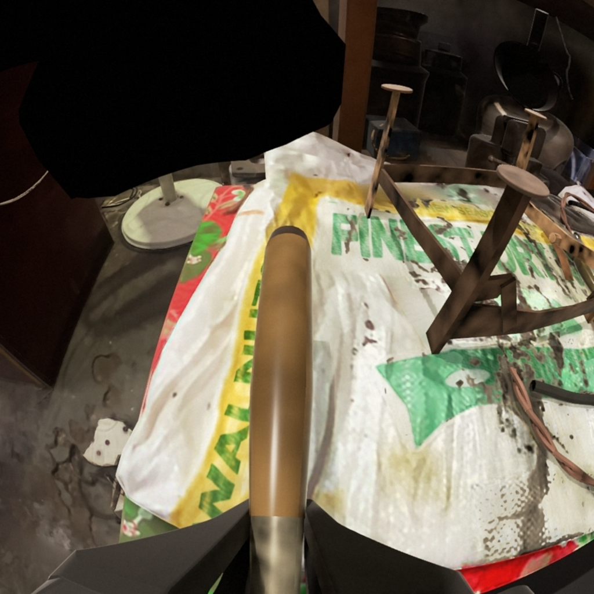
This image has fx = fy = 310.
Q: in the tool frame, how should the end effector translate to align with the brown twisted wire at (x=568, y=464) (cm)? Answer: Right by 19.6 centimetres, down by 3.7 centimetres
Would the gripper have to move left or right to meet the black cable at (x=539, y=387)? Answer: Right
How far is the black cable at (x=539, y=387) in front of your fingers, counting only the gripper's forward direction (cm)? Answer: Approximately 8.1 centimetres
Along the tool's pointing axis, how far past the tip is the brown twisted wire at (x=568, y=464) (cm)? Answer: Approximately 4.3 centimetres
